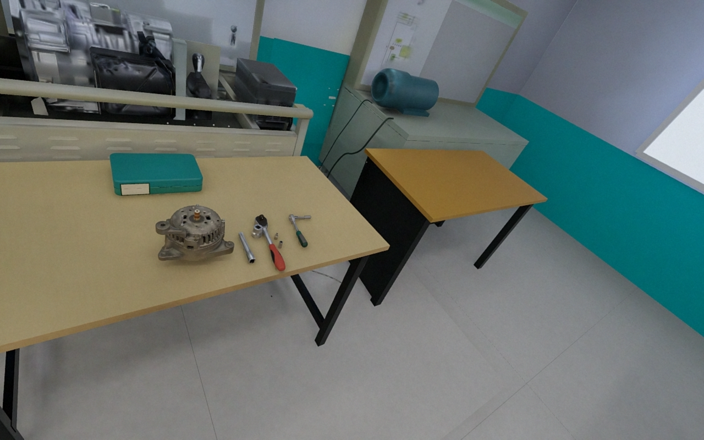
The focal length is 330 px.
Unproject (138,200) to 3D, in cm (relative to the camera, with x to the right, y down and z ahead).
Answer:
(-65.9, -6.0, 100.3)

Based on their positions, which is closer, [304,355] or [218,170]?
[218,170]

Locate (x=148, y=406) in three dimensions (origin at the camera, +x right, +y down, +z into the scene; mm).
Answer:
(-769, 705, 1228)

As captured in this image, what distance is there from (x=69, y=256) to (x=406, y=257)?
1362mm

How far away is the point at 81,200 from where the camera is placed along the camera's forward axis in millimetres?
933

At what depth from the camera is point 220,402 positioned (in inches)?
51.83

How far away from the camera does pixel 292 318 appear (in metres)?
1.72

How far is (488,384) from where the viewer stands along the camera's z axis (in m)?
1.80

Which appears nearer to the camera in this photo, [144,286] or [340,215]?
[144,286]

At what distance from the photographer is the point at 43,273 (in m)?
0.74

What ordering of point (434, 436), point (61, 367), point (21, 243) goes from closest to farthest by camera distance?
point (21, 243) → point (61, 367) → point (434, 436)

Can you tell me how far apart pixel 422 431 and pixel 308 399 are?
549 mm

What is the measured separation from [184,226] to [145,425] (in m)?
0.88

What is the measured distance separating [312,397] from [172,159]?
1.14 m

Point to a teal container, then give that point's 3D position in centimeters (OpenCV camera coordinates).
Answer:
[128,179], at (-67.1, -12.2, 97.9)

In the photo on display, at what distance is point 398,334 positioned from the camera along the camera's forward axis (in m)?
1.87

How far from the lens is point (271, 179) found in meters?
1.32

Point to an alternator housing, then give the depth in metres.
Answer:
[176,233], 0.779 metres

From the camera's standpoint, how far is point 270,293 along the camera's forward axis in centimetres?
179.2
